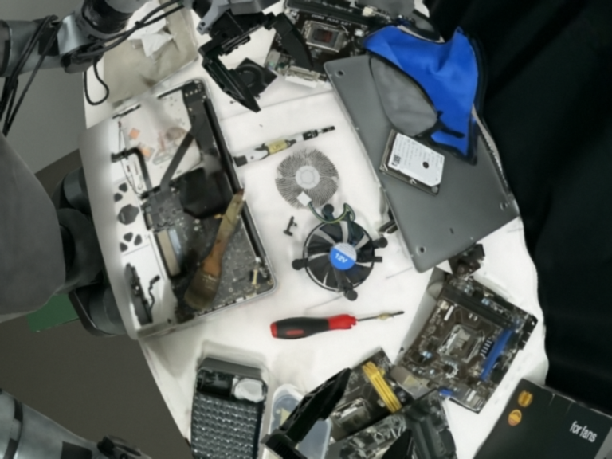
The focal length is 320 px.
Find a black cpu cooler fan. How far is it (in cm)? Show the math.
Position in the image: (339, 270)
Endpoints: (308, 275), (353, 210)
Apparent size = √((353 - 308)² + (275 - 210)²) = 79 px
True size ≈ 10.1 cm
Distance = focal length × true size / apparent size = 320 × 10.1 / 79 = 40.9 cm
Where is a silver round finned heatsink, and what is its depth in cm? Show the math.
Position in the image: (322, 172)
Endpoints: (285, 200), (327, 157)
Apparent size = √((327 - 285)² + (200 - 157)²) = 60 px
True size ≈ 8.5 cm
Distance = focal length × true size / apparent size = 320 × 8.5 / 60 = 45.3 cm
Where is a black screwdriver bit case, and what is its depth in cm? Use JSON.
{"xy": [242, 388], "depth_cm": 36.8}
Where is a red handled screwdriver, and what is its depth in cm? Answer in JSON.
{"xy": [309, 328], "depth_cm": 40.0}
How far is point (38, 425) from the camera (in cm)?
14.6
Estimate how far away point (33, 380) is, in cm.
100.5
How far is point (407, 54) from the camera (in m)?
0.440
